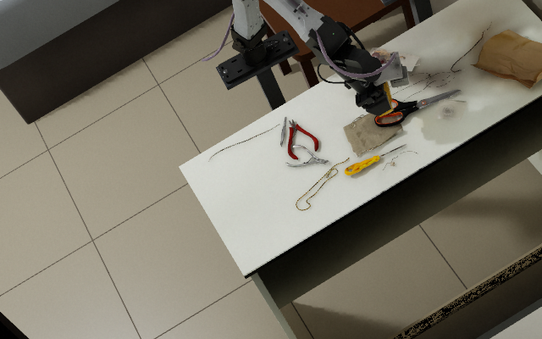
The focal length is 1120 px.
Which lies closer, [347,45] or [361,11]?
[347,45]

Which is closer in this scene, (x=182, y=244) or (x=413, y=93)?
(x=413, y=93)

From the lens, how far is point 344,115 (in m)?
2.747

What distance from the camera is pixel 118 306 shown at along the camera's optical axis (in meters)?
3.517

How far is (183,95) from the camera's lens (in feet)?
12.855

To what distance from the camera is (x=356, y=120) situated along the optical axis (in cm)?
272.4

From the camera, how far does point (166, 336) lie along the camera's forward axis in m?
3.410

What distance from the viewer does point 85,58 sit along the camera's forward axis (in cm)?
394.5

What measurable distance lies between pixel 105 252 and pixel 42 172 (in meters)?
0.448

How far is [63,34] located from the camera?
12.544 ft

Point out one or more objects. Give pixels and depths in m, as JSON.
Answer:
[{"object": "beige fabric pouch", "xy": [360, 139], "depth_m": 2.692}, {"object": "yellow handled screwdriver", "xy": [363, 163], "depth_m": 2.636}, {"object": "brown paper bag", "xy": [517, 64], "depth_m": 2.647}, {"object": "red handled pliers", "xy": [314, 138], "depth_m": 2.724}, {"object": "silver nipper pliers", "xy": [328, 162], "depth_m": 2.681}]

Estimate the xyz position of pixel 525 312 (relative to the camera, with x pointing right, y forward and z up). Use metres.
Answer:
(0.717, 3.165, -0.402)

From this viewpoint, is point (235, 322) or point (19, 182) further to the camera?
point (19, 182)

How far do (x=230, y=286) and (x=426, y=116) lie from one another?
103.2 centimetres

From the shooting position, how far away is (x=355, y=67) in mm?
2478

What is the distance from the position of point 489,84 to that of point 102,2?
1603 millimetres

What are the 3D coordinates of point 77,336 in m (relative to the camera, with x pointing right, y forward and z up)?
(-0.603, 3.497, -0.521)

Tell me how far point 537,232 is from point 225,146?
1.030m
